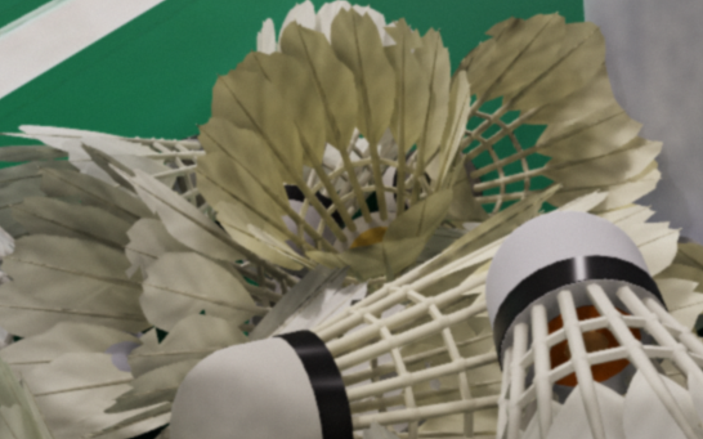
| line length the spot at pixel (x=498, y=205) to the cream shuttlecock at (x=272, y=90) (millimetres) | 84 |
| the cream shuttlecock at (x=272, y=90) vs the spot at pixel (x=502, y=303) depth delta (millimetres) | 100 |
| the spot at pixel (x=549, y=234) distance from the spot at pixel (x=502, y=303) (millimetres) | 12 |
| depth at the spot at pixel (x=671, y=273) (millimetres) | 228 |
| the spot at pixel (x=549, y=234) z-depth (millimetres) | 174 |
| depth of the spot at pixel (x=332, y=222) (millimetres) | 301 |
| the spot at pixel (x=585, y=112) camera distance (millimetres) | 305 |
| which nearer the spot at pixel (x=281, y=433) or the spot at pixel (x=498, y=205) | spot at pixel (x=281, y=433) |
